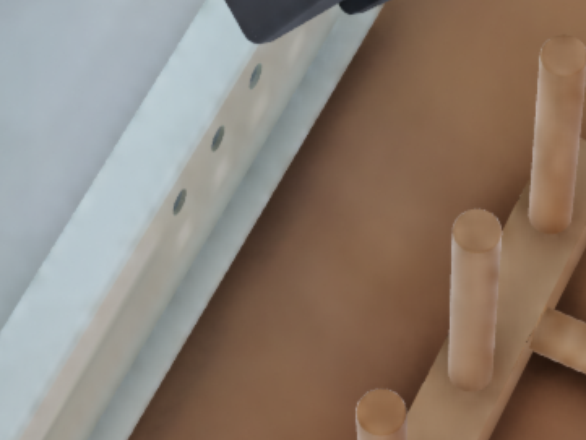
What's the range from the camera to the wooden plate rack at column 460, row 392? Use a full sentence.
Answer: In this image, the depth of the wooden plate rack at column 460, row 392 is roughly 579 mm.
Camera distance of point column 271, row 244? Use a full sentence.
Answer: From the lens, point column 271, row 244 is about 613 mm away.
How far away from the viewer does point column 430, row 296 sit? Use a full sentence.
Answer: From the lens, point column 430, row 296 is about 607 mm away.
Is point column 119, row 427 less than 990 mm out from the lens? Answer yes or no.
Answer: yes
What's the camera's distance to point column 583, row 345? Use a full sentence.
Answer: Seen from the camera, point column 583, row 345 lies at a depth of 586 mm.
